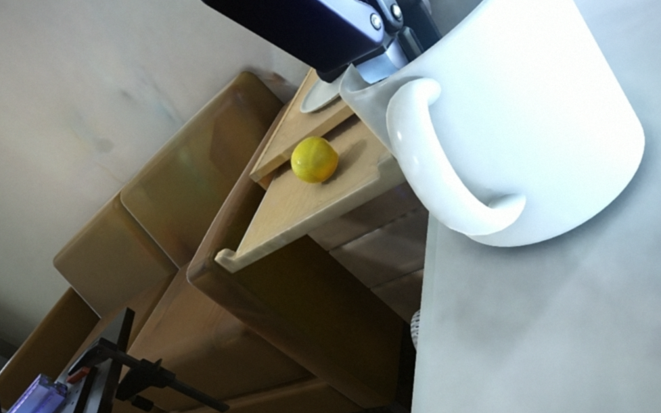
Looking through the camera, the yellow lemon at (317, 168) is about 24.5 inches away.
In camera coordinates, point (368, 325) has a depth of 42.3 inches.
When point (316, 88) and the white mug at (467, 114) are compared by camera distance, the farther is point (316, 88).
